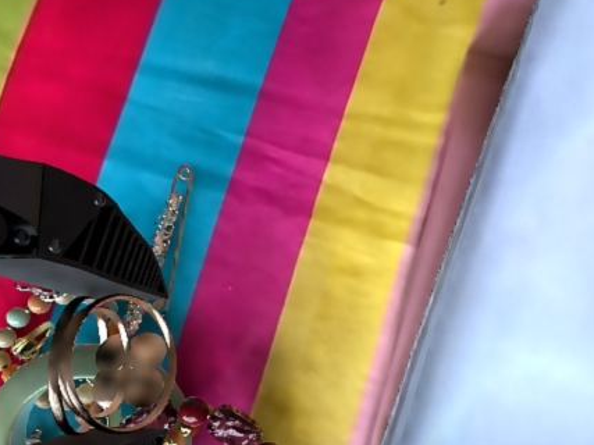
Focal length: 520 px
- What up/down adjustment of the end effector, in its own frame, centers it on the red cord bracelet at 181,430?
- Down: 29 mm.
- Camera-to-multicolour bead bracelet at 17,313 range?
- Approx. 252 mm.
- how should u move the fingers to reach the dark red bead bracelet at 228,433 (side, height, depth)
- Right: 17 mm, down: 30 mm, forward: 46 mm.
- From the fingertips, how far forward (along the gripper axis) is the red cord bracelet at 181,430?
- Approx. 47 mm.
